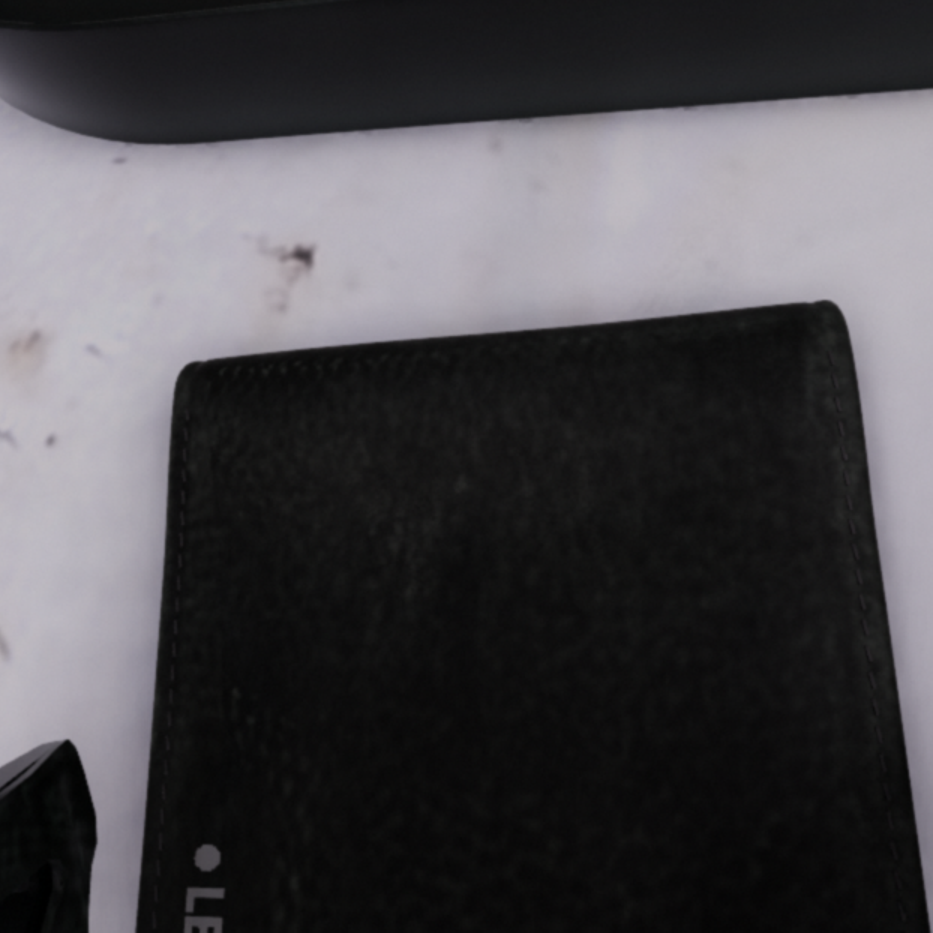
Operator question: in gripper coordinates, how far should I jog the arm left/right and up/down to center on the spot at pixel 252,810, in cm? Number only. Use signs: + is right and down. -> [-3.3, 1.6]
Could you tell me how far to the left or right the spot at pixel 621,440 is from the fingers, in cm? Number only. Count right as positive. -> 1.4
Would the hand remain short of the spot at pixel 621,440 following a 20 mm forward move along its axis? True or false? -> true
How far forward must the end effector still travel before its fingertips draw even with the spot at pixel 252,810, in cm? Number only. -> 1.2
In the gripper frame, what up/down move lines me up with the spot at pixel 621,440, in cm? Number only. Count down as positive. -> -2.6
